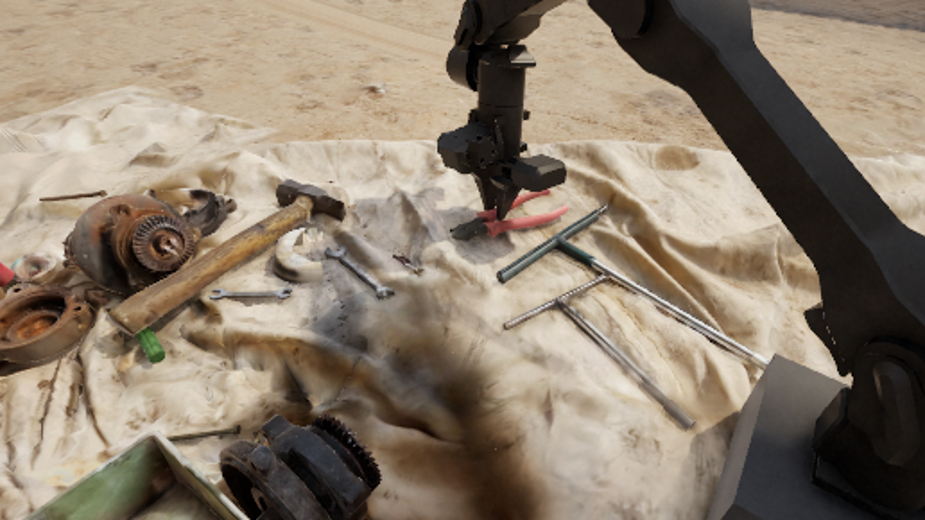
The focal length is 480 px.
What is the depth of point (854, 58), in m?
1.348
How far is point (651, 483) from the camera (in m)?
0.380
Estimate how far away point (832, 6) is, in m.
1.885
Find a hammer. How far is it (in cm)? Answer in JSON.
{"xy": [203, 271], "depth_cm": 53.0}
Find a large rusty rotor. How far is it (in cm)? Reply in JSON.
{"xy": [135, 228], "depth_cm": 50.5}
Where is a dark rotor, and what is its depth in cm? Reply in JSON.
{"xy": [314, 479], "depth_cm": 29.1}
